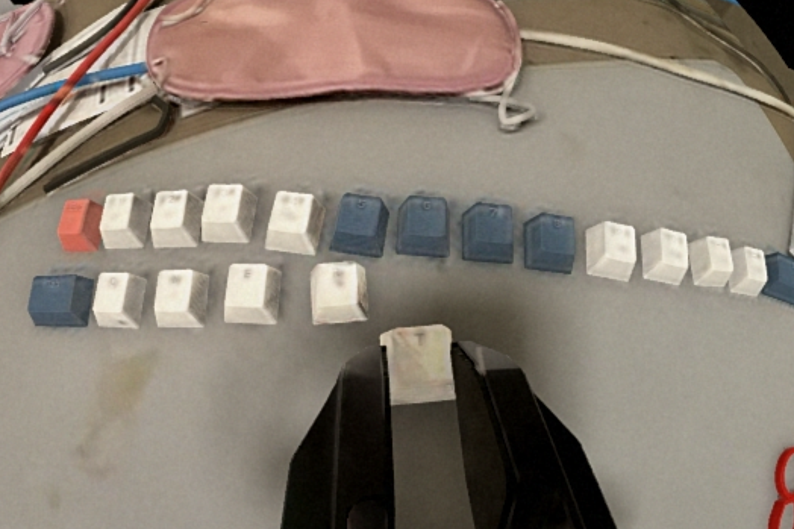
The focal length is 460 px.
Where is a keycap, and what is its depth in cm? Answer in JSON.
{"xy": [225, 226], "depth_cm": 14.5}
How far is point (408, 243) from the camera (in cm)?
14.9
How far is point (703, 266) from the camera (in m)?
0.15
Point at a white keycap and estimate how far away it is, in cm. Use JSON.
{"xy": [350, 302], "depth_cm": 13.9}
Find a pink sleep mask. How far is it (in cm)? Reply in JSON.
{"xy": [344, 43], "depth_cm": 16.8}
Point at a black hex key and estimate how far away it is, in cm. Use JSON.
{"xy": [117, 152], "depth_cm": 15.8}
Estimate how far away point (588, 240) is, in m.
0.16
